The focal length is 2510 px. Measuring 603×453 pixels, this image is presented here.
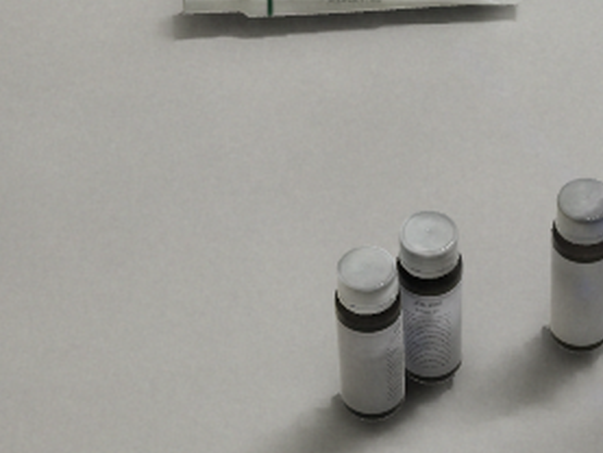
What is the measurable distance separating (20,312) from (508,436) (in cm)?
19.7

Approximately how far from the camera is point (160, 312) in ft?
3.193

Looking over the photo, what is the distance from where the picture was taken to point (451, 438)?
0.927 meters

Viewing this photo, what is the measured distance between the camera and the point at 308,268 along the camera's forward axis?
98.3cm

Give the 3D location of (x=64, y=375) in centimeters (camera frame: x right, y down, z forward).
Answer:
(-9.0, 5.7, 95.6)

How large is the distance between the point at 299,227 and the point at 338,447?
0.108 meters

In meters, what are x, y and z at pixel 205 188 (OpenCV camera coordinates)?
(-0.038, -0.015, 1.013)

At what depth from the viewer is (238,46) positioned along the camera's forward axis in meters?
1.064

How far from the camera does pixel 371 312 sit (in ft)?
2.897

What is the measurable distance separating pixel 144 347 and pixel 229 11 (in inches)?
7.16

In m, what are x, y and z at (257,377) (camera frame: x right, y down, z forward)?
(-0.016, 0.057, 0.950)

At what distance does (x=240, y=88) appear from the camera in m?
1.048

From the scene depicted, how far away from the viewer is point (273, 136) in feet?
3.378

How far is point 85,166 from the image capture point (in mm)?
1024

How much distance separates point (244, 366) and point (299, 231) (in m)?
0.069

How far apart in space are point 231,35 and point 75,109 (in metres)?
0.076

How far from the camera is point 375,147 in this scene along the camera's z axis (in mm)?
1023
